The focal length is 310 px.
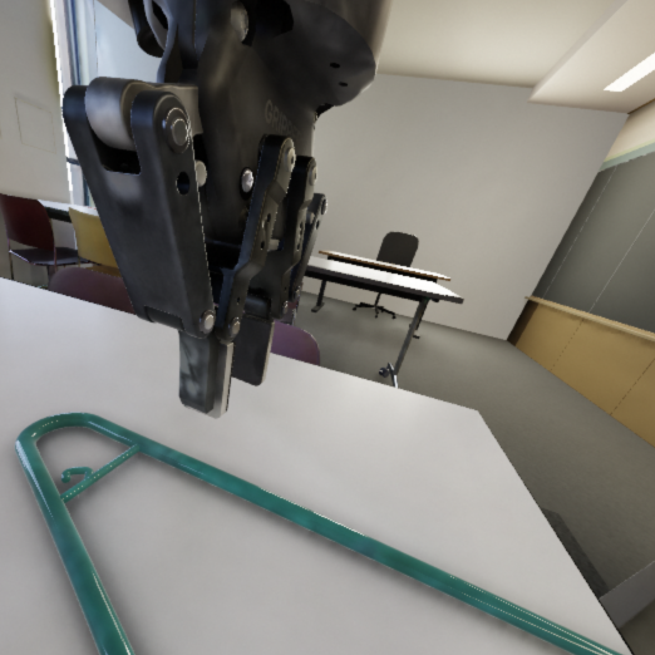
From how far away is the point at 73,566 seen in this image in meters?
0.085

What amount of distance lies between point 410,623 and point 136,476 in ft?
0.497

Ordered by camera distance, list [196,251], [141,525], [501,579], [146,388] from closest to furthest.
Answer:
[196,251]
[141,525]
[501,579]
[146,388]

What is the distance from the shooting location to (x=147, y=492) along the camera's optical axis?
135 mm

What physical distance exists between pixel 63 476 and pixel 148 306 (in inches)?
4.54

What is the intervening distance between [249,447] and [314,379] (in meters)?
0.143

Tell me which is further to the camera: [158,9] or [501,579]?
[501,579]

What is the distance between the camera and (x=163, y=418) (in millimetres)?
197

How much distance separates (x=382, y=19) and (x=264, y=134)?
0.042m

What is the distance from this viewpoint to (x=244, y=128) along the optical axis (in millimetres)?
98

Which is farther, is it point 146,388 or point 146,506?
point 146,388

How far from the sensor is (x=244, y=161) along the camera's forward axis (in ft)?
0.331

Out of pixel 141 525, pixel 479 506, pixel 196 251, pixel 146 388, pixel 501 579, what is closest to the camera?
pixel 196 251

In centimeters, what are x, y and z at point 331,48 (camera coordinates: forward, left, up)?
(10.2, 0.2, 7.1)

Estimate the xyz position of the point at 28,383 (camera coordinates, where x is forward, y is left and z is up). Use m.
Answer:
(0.191, 0.227, -0.045)

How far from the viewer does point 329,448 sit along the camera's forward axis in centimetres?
21.8

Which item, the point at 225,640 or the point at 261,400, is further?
the point at 261,400

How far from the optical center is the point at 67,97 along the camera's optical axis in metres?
0.067

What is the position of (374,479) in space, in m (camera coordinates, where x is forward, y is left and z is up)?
(0.198, -0.029, -0.108)

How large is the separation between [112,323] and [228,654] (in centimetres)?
36.3

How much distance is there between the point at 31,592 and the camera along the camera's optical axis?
0.258 ft

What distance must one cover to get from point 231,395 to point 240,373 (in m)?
0.102

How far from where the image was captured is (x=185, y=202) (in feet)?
0.249
